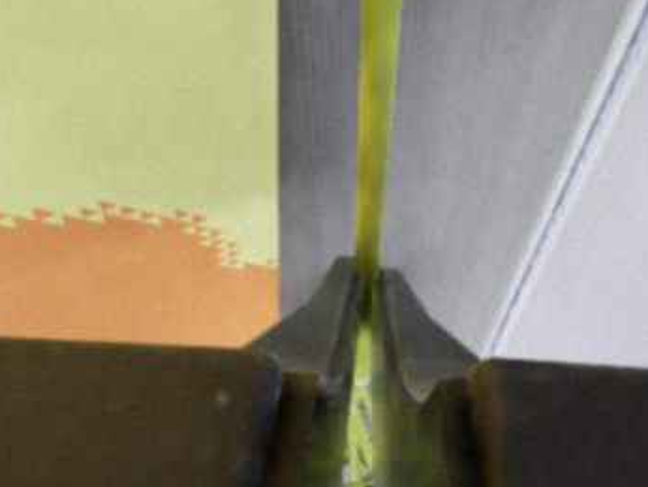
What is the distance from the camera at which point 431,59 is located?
0.156 metres

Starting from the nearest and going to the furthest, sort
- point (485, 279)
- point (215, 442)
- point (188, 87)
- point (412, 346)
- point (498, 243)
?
point (215, 442) → point (412, 346) → point (188, 87) → point (498, 243) → point (485, 279)

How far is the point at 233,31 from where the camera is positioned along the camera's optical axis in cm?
11.6

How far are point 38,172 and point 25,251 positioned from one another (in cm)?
1.9

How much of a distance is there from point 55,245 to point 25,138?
27 millimetres

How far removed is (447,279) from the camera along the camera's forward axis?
270mm

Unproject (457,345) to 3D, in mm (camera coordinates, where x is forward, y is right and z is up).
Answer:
(95, 21, -16)

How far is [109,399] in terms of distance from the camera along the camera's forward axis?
0.035 m

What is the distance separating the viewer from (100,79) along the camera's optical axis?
109mm

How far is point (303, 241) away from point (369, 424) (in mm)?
211

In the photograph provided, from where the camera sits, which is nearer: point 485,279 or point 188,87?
point 188,87

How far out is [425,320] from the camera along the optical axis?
0.107 m

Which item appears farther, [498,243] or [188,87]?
[498,243]

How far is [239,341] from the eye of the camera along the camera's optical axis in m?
0.200

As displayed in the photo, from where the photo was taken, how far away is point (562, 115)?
0.719 ft

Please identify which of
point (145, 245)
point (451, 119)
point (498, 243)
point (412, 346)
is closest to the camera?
point (412, 346)

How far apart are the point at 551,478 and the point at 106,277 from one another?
0.128 meters

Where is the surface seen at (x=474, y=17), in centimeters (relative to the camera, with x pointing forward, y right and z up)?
(15.4, 3.7, 5.6)

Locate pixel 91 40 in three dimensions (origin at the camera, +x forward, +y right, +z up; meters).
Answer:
(0.103, -0.037, 0.032)

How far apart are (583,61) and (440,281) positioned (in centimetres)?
10.7

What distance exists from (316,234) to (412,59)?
5.8 centimetres

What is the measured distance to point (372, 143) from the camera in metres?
0.101

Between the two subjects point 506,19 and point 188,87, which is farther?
point 506,19
